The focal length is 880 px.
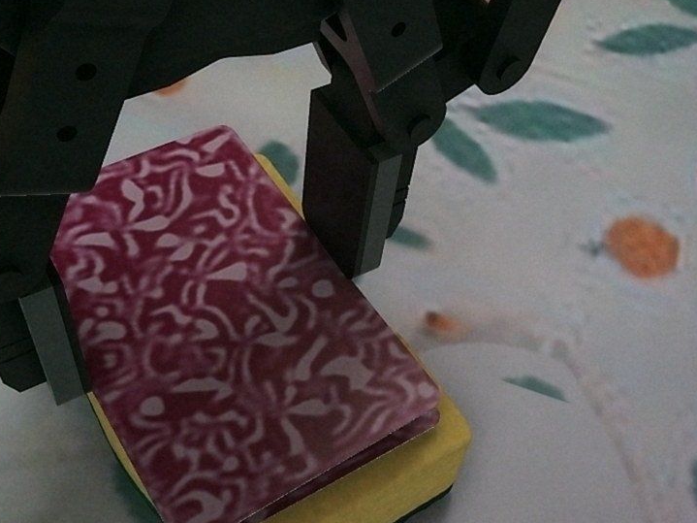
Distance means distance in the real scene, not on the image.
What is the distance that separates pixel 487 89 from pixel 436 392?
0.058m

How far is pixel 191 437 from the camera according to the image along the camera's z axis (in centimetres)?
16.0

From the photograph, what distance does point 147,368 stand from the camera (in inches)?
6.61

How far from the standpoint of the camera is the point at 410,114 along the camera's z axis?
0.488 ft

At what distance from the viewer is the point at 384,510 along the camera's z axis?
18.8cm

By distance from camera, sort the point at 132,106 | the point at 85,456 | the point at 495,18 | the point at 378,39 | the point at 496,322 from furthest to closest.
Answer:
the point at 132,106, the point at 496,322, the point at 85,456, the point at 495,18, the point at 378,39

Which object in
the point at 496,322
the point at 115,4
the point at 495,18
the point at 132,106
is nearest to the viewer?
the point at 115,4

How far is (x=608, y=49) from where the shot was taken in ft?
1.074

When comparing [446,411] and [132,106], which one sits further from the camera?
[132,106]

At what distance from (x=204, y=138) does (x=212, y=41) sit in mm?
92

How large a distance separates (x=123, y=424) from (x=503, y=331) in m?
0.119

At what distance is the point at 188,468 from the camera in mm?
157

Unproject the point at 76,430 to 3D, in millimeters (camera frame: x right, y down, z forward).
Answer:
(-66, 41, 213)

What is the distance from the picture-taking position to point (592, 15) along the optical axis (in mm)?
340

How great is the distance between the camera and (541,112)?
30.2 cm

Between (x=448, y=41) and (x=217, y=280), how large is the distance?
2.69 inches

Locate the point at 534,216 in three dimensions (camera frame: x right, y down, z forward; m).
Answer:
(0.058, -0.014, 0.271)

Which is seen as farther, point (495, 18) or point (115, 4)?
point (495, 18)

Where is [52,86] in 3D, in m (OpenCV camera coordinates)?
(-0.034, -0.020, 0.099)

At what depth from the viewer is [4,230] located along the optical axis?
0.388 ft

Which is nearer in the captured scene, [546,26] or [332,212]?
[546,26]

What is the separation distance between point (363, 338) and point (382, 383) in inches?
0.43

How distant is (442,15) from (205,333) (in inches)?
2.98
